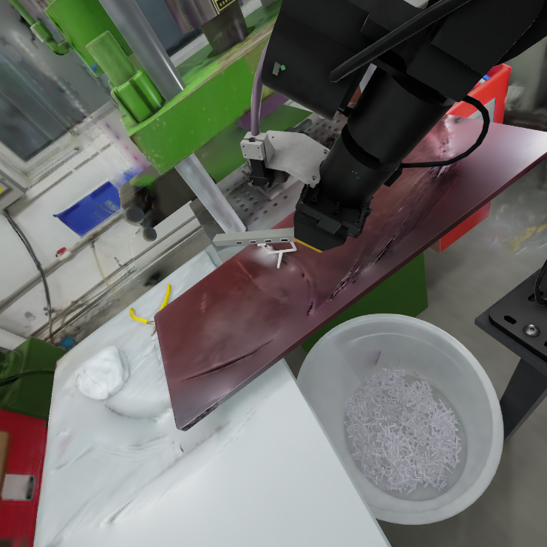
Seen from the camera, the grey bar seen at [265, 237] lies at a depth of 39.0 centimetres.
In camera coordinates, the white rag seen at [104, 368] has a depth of 57.4 centimetres.
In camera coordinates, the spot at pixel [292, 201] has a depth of 56.9 centimetres.
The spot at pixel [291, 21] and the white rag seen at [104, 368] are 62.9 centimetres apart.
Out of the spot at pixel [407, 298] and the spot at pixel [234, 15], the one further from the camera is the spot at pixel [407, 298].
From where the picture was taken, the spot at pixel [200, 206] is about 72.0 centimetres away.
